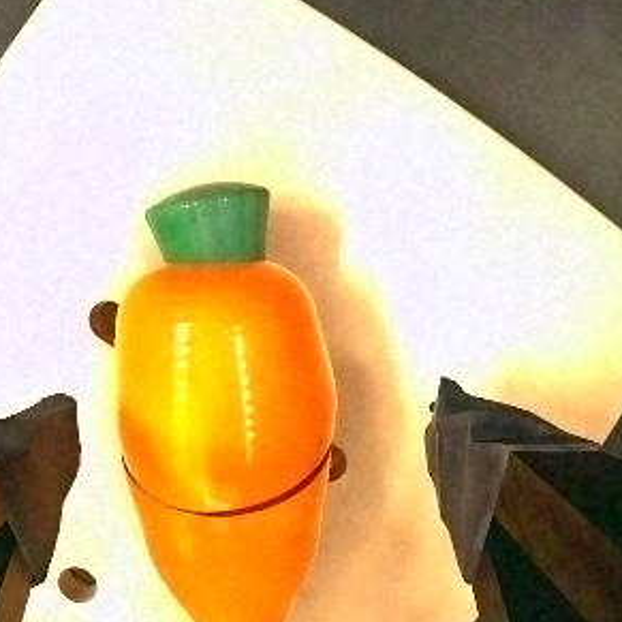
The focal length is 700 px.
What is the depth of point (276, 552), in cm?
10.5
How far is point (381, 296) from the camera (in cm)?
13.4
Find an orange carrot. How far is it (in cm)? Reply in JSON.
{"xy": [234, 426], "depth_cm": 9.9}
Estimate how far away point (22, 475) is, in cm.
8.2
